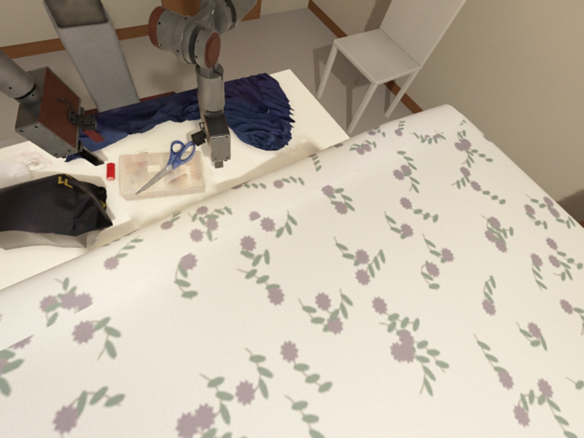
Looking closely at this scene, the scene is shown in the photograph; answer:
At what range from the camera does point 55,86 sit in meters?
0.542

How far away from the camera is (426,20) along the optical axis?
5.442 feet

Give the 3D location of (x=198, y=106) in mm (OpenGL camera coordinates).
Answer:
(-294, 352, -868)

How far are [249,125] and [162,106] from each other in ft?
0.899

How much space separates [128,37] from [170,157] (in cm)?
191.9

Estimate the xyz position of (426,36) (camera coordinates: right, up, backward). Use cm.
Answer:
(82.3, 112.1, -169.8)

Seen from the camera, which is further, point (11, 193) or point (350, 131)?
point (350, 131)

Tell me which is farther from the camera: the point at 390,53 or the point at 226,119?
the point at 390,53

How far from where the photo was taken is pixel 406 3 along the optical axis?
1.706 metres

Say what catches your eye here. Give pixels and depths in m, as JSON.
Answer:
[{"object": "translucent plastic organizer box", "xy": [183, 176], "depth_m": 0.732}, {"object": "navy blue cloth", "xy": [275, 124], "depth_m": 0.868}, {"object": "black garment", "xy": [27, 205], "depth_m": 0.560}, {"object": "blue handled scissors", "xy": [174, 158], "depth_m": 0.737}]

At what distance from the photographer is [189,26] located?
460 mm

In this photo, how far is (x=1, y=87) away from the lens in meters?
0.456

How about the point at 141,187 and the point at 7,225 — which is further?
the point at 141,187

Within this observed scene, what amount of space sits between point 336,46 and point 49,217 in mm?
1800

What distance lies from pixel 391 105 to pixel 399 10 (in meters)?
0.580

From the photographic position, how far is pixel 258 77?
1.005 meters

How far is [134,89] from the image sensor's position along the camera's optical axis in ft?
3.205

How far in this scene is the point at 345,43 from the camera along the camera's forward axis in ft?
5.760
